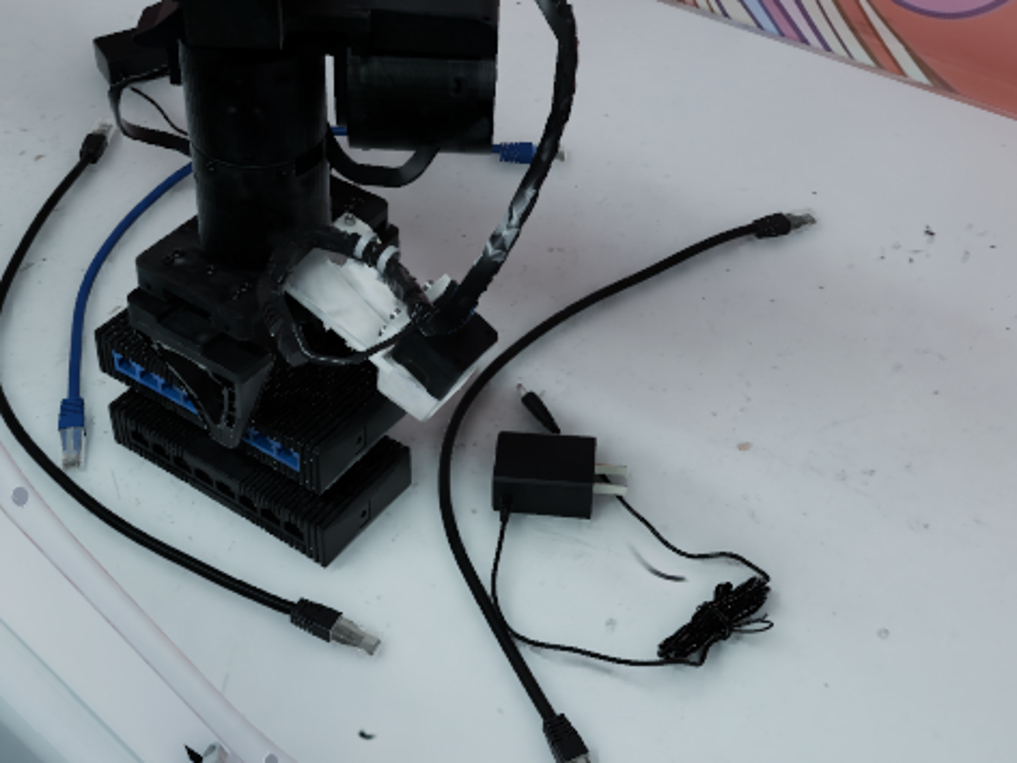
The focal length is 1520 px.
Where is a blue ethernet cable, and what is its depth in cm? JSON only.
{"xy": [182, 173], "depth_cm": 93.9}
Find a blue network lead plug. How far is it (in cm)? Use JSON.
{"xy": [72, 445], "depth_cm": 75.9}
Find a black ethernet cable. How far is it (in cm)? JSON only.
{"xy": [505, 361], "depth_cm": 82.0}
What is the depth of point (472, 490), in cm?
75.5
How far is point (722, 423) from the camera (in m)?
0.794
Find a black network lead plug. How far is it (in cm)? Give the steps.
Position in the image: (360, 634)
Edges: (293, 608), (380, 647)
Span in the image = sqrt((380 - 293)**2 + (647 - 608)**2) = 95 px
Actual span ~ 4.4 cm
Distance from the camera = focal length * actual span / span in the image = 1520 * 4.4 / 95 = 70.4 cm
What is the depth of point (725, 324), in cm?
85.4
